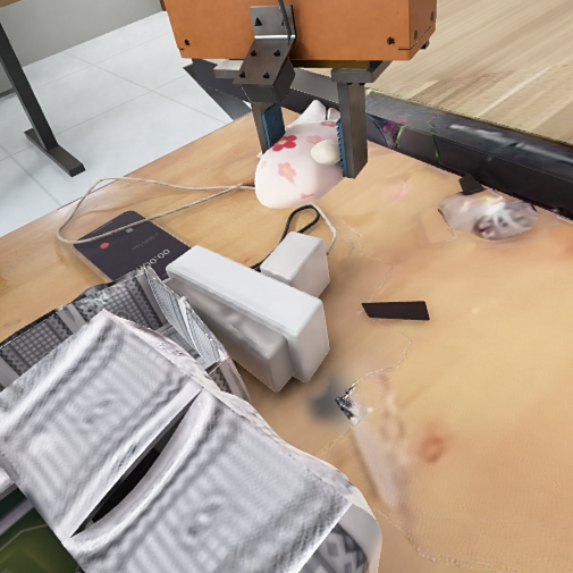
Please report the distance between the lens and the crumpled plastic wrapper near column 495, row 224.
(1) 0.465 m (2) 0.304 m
1
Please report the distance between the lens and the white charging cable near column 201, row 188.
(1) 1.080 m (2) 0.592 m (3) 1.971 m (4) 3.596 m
2
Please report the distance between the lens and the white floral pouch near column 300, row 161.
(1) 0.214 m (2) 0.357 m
2
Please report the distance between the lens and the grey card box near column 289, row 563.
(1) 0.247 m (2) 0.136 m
2
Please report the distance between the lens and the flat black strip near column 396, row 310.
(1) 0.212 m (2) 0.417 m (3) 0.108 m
2
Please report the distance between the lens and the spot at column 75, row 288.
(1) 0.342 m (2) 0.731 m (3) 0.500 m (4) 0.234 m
3
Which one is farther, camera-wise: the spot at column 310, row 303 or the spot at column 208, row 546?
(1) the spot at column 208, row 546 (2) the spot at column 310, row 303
2
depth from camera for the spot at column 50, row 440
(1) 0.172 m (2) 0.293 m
1
